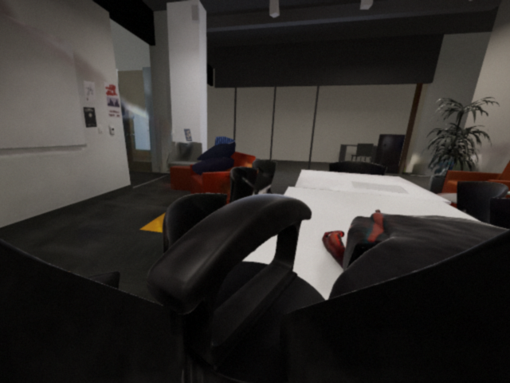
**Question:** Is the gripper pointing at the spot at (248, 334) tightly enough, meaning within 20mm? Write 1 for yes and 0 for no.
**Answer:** 1

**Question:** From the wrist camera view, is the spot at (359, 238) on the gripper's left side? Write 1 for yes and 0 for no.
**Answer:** 0

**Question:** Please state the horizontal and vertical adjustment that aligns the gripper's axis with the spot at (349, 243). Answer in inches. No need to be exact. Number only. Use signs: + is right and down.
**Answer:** 9, 5

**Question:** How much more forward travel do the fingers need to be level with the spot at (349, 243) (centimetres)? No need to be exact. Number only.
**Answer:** 36

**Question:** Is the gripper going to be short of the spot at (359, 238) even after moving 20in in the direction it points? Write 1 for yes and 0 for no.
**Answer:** 0

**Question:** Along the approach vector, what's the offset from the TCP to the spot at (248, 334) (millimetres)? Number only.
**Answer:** 6

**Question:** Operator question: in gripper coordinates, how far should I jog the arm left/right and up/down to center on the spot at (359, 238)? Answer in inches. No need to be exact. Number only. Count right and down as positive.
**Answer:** 9, 4

